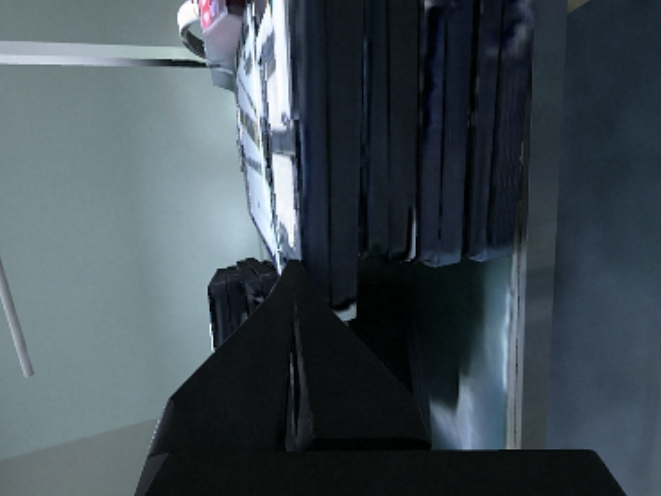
Tell me the distance from the camera to the surface at (552, 52). [inches] Use a full sentence.

The surface at (552, 52) lies at roughly 5.4 in from the camera.

what is distance between the surface at (570, 70) and the surface at (154, 453)
[inches] Use a full sentence.

The vector from the surface at (570, 70) to the surface at (154, 453) has a length of 13.5 in.

For this image, is the camera closer to the surface at (423, 298) or not, when compared with the surface at (154, 453)?

no

Give me the depth of the surface at (513, 15). [inches] Use a full sentence.

The distance from the camera to the surface at (513, 15) is 4.9 in.

The surface at (332, 289) — depth in inches? Use a full sentence.

The camera is separated from the surface at (332, 289) by 4.9 in.

